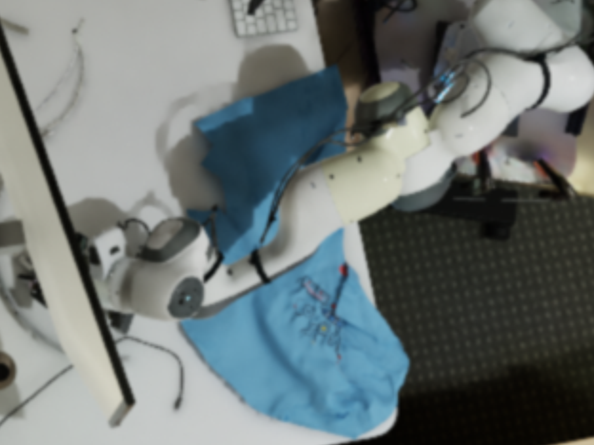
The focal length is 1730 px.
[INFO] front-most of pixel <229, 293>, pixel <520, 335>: Pixel <229, 293>.
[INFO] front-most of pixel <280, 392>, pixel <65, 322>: Pixel <65, 322>.
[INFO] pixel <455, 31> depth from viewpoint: 3.3 meters.
